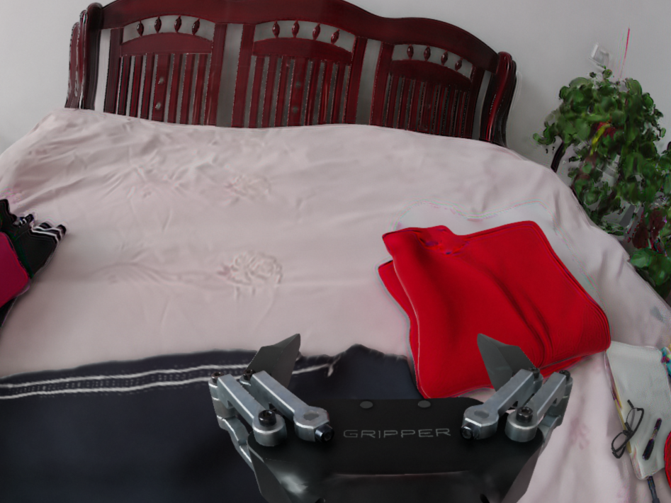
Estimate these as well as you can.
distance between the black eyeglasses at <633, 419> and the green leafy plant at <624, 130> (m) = 0.921
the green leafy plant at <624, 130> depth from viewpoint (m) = 0.805
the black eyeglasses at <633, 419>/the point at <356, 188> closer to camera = black eyeglasses at <633, 419>
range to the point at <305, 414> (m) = 0.098
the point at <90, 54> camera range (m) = 0.897
